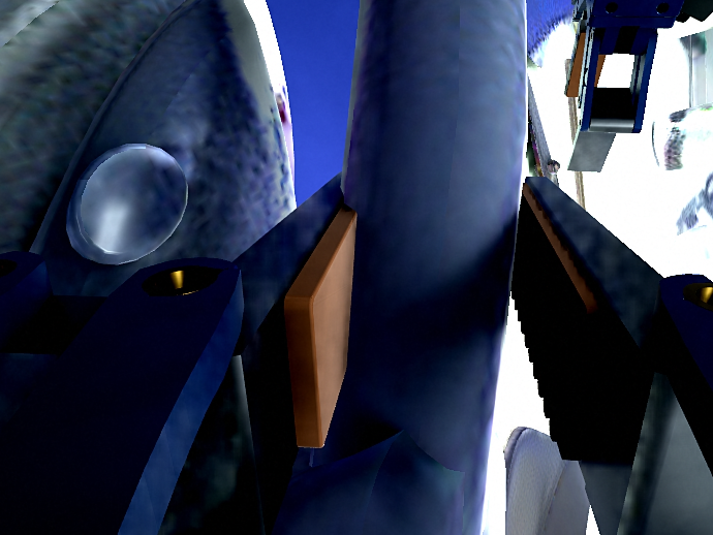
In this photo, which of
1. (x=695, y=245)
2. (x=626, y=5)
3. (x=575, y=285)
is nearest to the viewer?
(x=575, y=285)

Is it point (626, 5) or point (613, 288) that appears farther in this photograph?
point (626, 5)

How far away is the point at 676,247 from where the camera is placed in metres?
0.665

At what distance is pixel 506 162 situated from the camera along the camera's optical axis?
0.078m

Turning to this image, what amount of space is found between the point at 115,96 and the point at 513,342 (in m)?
0.333

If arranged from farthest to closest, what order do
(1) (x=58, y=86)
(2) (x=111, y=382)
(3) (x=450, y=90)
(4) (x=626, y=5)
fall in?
1. (4) (x=626, y=5)
2. (1) (x=58, y=86)
3. (3) (x=450, y=90)
4. (2) (x=111, y=382)

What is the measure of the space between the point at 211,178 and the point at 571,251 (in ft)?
0.298

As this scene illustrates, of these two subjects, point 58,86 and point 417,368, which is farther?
point 58,86

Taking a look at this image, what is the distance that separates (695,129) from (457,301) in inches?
27.13

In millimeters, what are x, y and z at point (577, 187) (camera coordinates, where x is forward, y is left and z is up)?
(470, -220, 79)

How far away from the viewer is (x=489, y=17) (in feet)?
0.263

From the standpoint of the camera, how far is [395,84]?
7.9 centimetres

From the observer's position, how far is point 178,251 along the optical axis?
0.378ft

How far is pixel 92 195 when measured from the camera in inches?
3.85

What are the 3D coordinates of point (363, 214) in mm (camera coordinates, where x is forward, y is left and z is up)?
(78, -1, 8)

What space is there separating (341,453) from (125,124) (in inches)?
3.53

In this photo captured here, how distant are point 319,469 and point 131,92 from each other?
0.324ft

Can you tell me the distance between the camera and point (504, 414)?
14.72 inches

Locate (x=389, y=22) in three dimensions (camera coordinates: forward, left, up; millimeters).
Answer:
(84, -6, 42)

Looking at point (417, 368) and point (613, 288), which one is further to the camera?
point (417, 368)

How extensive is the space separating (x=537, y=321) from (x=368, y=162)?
3.6 centimetres

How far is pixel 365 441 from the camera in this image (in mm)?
71

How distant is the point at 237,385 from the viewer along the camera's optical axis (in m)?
0.043
